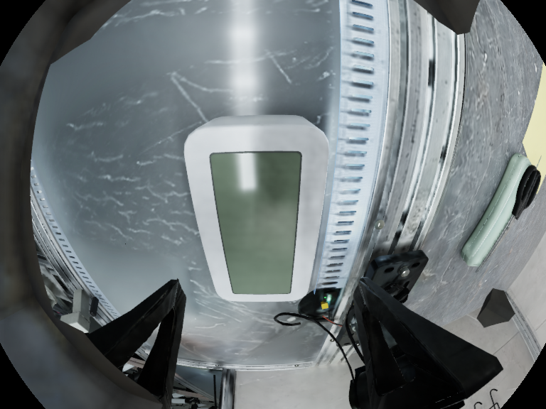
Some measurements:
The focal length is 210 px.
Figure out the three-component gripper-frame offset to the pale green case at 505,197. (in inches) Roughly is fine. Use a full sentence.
Using the gripper's own axes, the move from the fingertips to the pale green case is 12 inches right, 1 inch up and 3 inches forward.

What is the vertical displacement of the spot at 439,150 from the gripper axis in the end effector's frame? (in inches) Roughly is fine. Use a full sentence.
The vertical component of the spot at 439,150's offset from the gripper axis, in the wrist image, is 2 inches up.

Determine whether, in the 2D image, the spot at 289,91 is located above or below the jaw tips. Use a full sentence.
The spot at 289,91 appears above the jaw tips in the 2D image.

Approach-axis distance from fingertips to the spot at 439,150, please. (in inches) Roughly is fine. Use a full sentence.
The forward offset of the spot at 439,150 from the gripper's fingertips along the tool axis is 3 inches.

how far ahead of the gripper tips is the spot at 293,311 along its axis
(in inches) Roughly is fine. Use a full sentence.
Only counting the approach direction, the spot at 293,311 is forward of the fingertip plane by 3 inches.

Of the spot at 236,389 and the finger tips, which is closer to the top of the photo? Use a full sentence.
The finger tips are closer to the top edge than the spot at 236,389.

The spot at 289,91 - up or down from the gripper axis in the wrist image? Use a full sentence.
To point right at the spot at 289,91, the image-frame shift for the gripper is up.

